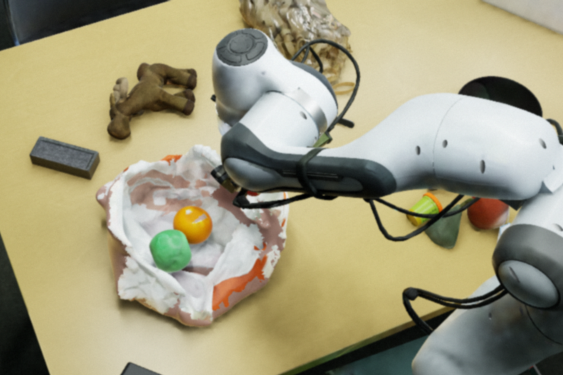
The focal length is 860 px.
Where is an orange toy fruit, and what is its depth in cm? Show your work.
Location: (197, 221)
Edges: (179, 210), (208, 237)
Size in pixels = √((208 - 179)² + (237 - 210)²) = 40 px
Physical size ≈ 7.4 cm
Depth = focal length × physical size / size in pixels = 860 × 7.4 / 40 = 159.1 cm
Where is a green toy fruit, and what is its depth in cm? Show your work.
Location: (168, 244)
Edges: (163, 230), (177, 271)
Size in pixels = √((177 - 163)² + (271 - 230)²) = 43 px
Physical size ≈ 7.7 cm
Depth = focal length × physical size / size in pixels = 860 × 7.7 / 43 = 154.0 cm
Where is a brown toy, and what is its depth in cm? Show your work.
Location: (123, 107)
Edges: (109, 110), (196, 77)
Size in pixels = √((196 - 109)² + (110 - 77)²) = 93 px
Physical size ≈ 19.9 cm
Depth = focal length × physical size / size in pixels = 860 × 19.9 / 93 = 184.0 cm
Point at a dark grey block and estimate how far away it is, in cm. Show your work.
Location: (63, 153)
Edges: (32, 149), (97, 166)
Size in pixels = √((97 - 32)² + (166 - 149)²) = 67 px
Physical size ≈ 13.0 cm
Depth = focal length × physical size / size in pixels = 860 × 13.0 / 67 = 166.9 cm
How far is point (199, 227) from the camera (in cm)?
155.9
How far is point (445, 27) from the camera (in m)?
1.909
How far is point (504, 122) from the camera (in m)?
0.906
